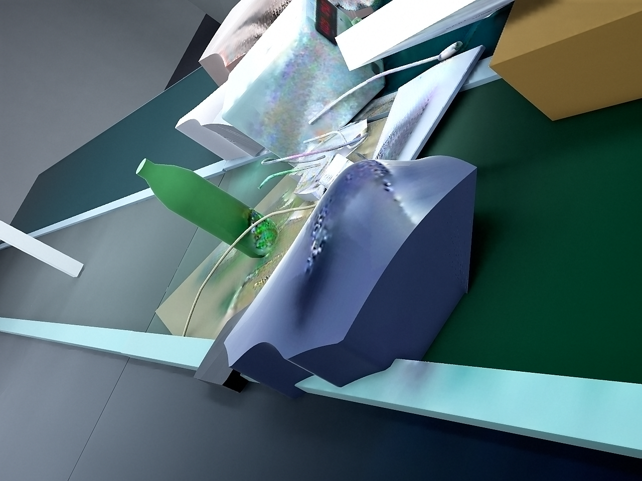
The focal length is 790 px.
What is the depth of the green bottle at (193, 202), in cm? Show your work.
Real size: about 6.5 cm
Opposite edges: (184, 218), (208, 180)
Apparent size = sqrt((208 - 184)^2 + (218 - 180)^2) = 45 px
Distance from the camera = focal length * real size / apparent size = 790 * 6.5 / 45 = 114.1 cm
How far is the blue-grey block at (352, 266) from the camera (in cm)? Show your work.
Real size: about 17.6 cm
Opposite edges: (300, 231), (442, 327)
Apparent size = sqrt((442 - 300)^2 + (327 - 231)^2) = 171 px
Distance from the camera = focal length * real size / apparent size = 790 * 17.6 / 171 = 81.3 cm
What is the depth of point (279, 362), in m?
0.857
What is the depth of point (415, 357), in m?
0.769
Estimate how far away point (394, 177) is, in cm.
77.6
